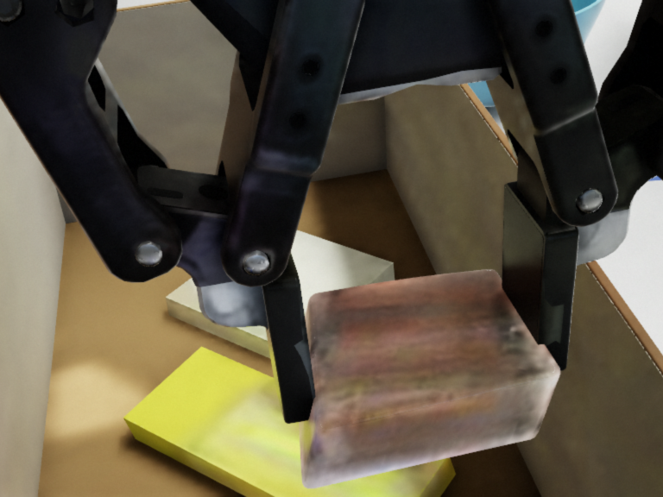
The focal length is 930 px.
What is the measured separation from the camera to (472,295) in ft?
0.69

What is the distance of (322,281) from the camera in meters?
0.45

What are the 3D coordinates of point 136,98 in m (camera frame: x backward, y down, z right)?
(-0.497, -0.080, -0.104)

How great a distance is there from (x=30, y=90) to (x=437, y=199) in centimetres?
31.1

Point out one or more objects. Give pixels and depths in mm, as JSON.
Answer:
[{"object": "small brown block", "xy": [422, 348], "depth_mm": 197}]

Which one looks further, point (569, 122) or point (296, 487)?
point (296, 487)

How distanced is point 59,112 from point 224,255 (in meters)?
0.04

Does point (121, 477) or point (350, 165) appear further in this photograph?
point (350, 165)

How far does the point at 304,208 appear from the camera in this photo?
0.52 meters

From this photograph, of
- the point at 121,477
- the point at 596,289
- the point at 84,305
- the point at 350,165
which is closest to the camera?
the point at 596,289

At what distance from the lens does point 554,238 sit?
18.0 centimetres

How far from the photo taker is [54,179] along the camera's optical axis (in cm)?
15.0

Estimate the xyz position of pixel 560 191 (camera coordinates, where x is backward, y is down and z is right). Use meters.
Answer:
(-0.170, -0.010, 0.042)

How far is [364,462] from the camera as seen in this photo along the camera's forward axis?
0.619 ft

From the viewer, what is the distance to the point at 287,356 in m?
0.18

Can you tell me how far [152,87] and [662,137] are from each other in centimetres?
36.6

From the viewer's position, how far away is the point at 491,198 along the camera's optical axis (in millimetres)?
349

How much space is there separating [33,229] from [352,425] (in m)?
0.30
